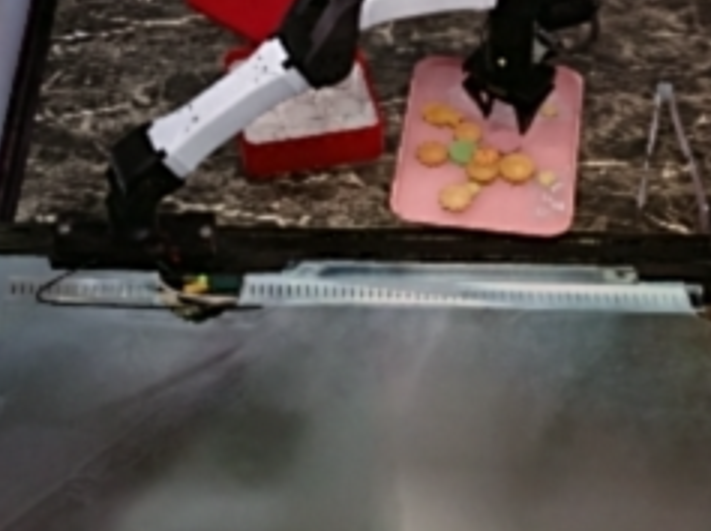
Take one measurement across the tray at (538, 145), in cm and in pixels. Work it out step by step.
Actual size ≈ 21.9 cm
Opposite edges: (402, 138), (575, 154)
Size in pixels = sqrt((575 - 402)^2 + (154 - 138)^2) = 174 px
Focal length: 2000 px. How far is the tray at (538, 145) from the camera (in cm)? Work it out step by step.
Distance = focal length * actual size / size in pixels = 2000 * 21.9 / 174 = 251.7 cm
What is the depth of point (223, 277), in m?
2.468
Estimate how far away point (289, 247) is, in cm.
249.4
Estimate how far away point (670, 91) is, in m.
2.609
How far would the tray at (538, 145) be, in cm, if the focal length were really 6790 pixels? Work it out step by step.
Distance = focal length * actual size / size in pixels = 6790 * 21.9 / 174 = 854.6 cm
